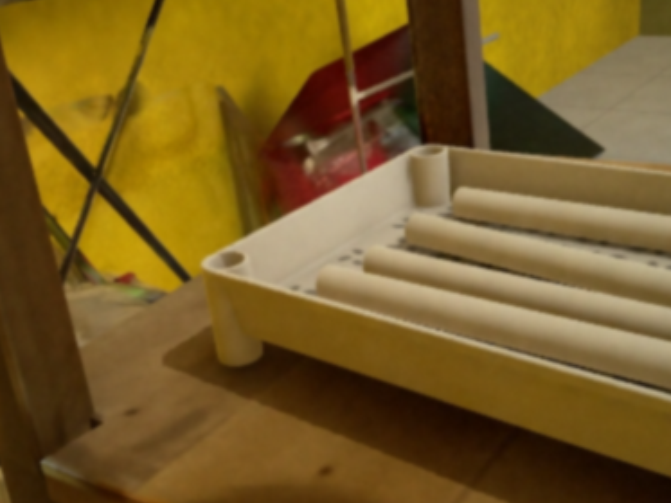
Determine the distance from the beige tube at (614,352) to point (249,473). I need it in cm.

14.8

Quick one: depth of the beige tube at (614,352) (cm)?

35.4

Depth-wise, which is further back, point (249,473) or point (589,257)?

point (589,257)

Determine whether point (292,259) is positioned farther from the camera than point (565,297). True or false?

True

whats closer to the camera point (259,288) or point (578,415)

point (578,415)

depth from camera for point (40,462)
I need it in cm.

39.6

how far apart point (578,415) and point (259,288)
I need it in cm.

14.5

